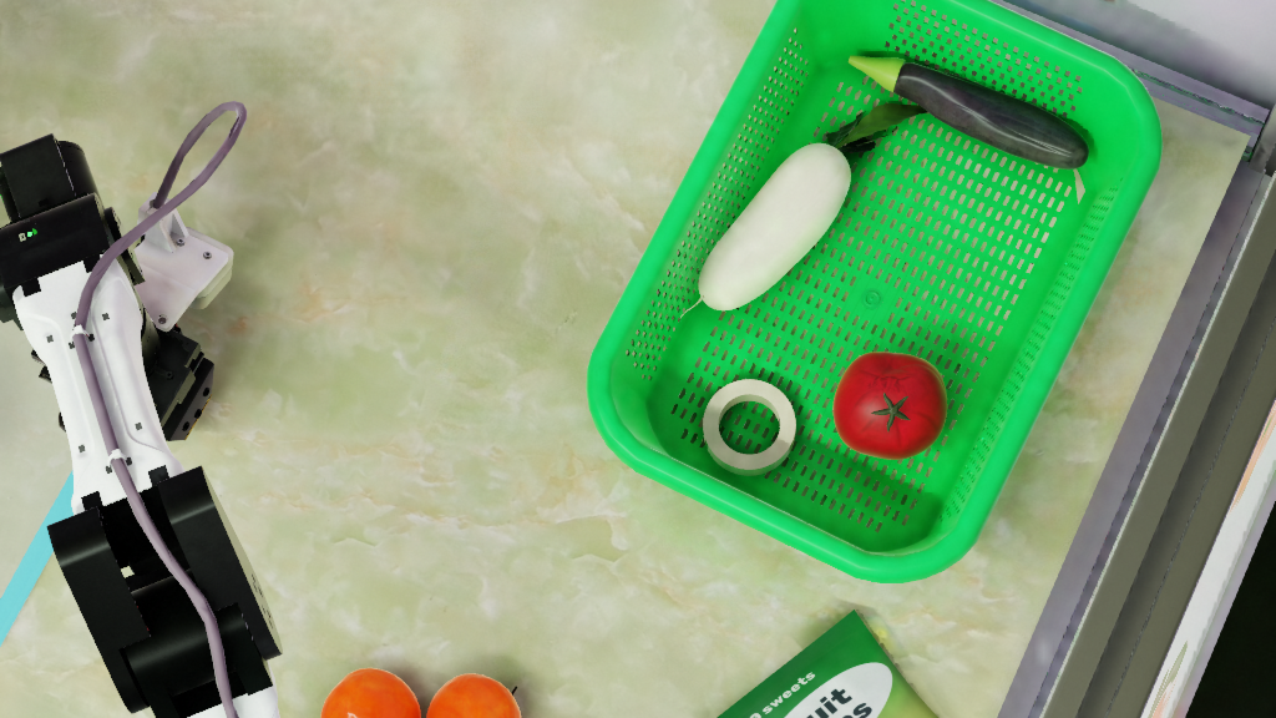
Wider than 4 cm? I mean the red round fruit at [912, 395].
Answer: yes
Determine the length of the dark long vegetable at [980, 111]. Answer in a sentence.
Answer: Judging from the image, the dark long vegetable at [980, 111] is about 17 cm long.
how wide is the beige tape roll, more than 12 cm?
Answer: no
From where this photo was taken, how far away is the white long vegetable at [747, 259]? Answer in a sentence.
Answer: The white long vegetable at [747, 259] has a depth from the camera of 211 cm.
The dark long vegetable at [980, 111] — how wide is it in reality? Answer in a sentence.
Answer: A gripper closing on the dark long vegetable at [980, 111] needs an opening of about 3 cm.
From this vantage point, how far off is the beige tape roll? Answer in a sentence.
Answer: The camera sees the beige tape roll at a depth of 211 cm.
